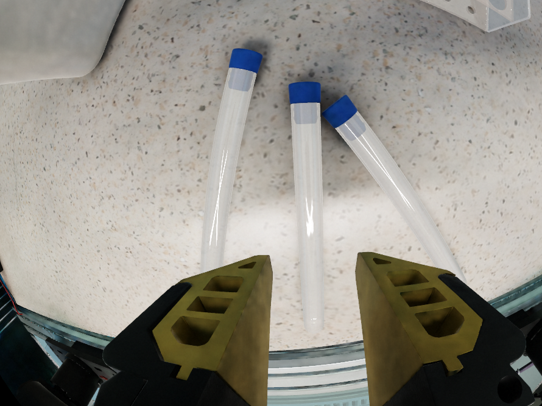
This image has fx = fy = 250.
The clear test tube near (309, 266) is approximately 0.014 m in width.
